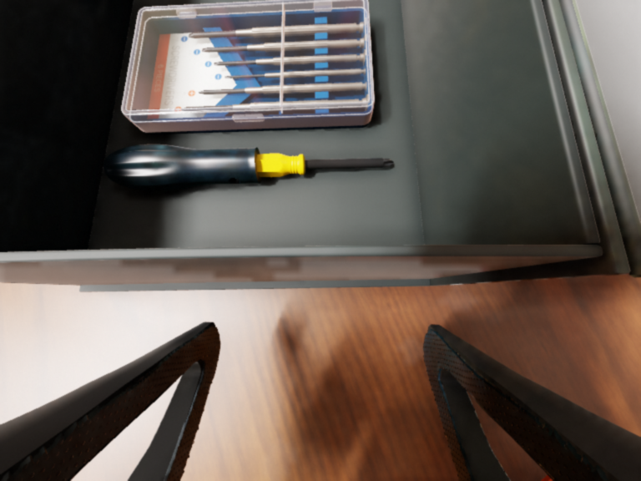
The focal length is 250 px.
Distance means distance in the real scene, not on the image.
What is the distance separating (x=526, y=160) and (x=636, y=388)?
137 mm

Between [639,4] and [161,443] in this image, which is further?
[639,4]

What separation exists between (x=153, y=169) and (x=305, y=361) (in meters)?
0.117

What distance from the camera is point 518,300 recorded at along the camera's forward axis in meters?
0.122

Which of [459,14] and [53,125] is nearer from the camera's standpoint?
[459,14]

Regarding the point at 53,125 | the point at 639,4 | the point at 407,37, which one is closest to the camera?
the point at 639,4

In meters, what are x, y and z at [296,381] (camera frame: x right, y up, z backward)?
(-0.011, -0.067, -0.118)

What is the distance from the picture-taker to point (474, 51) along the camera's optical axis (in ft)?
0.267

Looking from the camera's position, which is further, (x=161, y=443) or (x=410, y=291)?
(x=410, y=291)

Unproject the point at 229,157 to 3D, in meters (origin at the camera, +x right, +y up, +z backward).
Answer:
(-0.044, 0.040, -0.120)

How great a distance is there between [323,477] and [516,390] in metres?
0.101

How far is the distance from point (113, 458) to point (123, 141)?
161mm

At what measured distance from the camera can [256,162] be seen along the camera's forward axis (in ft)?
0.406

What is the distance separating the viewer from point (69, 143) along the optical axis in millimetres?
122

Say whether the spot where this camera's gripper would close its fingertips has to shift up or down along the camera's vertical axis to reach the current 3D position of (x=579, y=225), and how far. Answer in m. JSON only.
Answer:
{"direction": "up", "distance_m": 0.039}

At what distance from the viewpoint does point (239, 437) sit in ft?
0.375

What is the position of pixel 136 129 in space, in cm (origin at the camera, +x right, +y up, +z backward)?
(-10.7, 6.5, -14.4)

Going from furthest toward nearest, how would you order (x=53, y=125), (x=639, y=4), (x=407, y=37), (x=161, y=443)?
(x=407, y=37)
(x=53, y=125)
(x=639, y=4)
(x=161, y=443)

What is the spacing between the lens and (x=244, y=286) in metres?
0.125

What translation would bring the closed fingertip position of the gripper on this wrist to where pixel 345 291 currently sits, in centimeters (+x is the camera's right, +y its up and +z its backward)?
(1.2, 1.0, -3.2)

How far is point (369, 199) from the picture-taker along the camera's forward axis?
13.0cm

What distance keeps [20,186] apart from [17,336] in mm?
82

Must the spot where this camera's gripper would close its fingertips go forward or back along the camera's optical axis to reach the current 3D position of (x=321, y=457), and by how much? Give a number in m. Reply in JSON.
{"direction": "forward", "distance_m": 0.018}

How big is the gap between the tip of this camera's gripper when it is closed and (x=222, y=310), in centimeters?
6.0

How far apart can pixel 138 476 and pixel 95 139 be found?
6.16 inches

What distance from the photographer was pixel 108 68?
0.475 feet

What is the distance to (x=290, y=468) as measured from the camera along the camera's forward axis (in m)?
0.111
